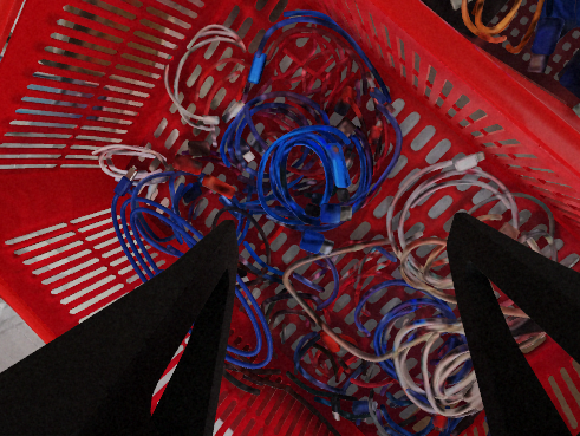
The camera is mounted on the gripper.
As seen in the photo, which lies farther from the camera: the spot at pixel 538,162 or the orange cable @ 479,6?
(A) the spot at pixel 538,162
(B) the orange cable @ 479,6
B
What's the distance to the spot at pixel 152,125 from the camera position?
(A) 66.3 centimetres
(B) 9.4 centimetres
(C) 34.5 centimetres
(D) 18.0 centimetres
C
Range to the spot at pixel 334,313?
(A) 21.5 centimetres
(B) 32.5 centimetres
B
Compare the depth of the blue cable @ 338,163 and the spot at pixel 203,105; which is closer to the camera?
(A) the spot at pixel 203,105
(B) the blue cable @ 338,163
B
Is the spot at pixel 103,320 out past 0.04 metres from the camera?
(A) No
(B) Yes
B
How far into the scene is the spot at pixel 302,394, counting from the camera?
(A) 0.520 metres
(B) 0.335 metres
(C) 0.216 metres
B
